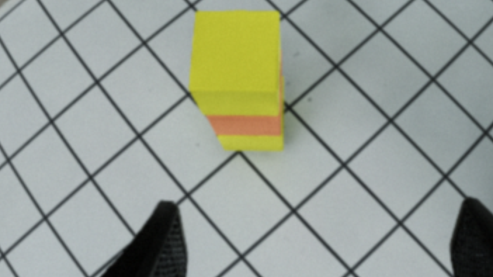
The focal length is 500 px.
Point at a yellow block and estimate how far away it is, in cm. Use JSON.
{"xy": [245, 56], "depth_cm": 19.5}
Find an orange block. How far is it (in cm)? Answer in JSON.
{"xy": [222, 127], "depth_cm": 23.8}
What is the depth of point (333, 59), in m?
0.30
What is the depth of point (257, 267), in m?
0.26
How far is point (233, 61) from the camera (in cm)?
19.4
